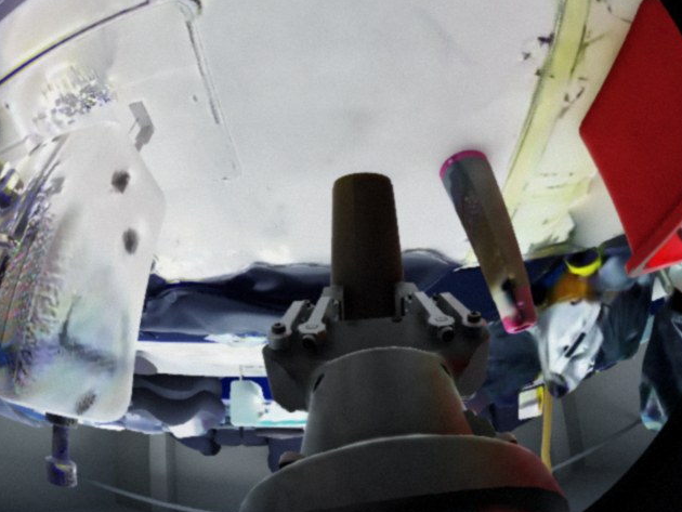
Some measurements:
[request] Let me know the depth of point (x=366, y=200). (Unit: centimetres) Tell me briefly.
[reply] About 20.7 centimetres.
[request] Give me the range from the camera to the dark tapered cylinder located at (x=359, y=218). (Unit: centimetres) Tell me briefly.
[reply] The dark tapered cylinder located at (x=359, y=218) sits about 20.5 centimetres away.
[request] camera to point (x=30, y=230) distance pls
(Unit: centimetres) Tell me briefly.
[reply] About 9.6 centimetres from the camera.
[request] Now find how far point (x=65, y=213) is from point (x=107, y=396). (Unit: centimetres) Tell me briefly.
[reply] Approximately 9.1 centimetres.
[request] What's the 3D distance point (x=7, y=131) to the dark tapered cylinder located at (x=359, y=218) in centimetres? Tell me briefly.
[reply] ~36.4 centimetres
